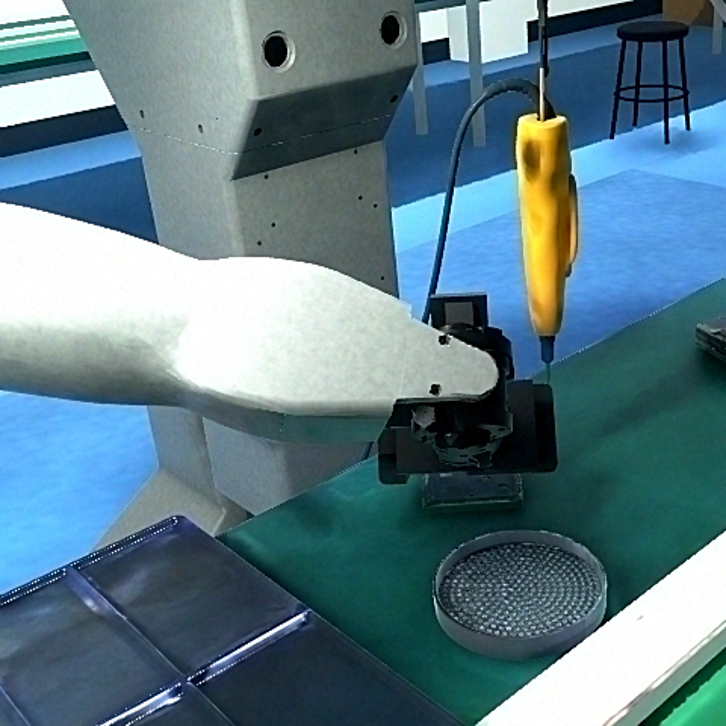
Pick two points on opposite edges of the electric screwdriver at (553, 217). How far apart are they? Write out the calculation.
Real span ≈ 4.2 cm
Opposite edges: (522, 220), (577, 216)
Span in pixels = √((577 − 522)² + (220 − 216)²) = 55 px
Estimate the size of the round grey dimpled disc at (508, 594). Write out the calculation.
Real span ≈ 11.8 cm
Opposite edges: (434, 594), (606, 594)
Span in pixels = 606 − 434 = 172 px
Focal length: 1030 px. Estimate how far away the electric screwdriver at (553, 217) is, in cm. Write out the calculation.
Depth = focal length × real span / span in pixels = 1030 × 4.2 / 55 = 78.7 cm
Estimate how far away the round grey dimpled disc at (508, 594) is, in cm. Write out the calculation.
Depth = focal length × real span / span in pixels = 1030 × 11.8 / 172 = 70.7 cm
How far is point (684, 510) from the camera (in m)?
0.81
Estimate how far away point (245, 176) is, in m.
0.91
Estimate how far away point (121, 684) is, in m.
0.62
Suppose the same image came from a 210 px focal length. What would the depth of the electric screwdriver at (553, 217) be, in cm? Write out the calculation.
Depth = focal length × real span / span in pixels = 210 × 4.2 / 55 = 16.0 cm
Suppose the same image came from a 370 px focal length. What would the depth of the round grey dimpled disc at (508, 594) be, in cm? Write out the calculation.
Depth = focal length × real span / span in pixels = 370 × 11.8 / 172 = 25.4 cm
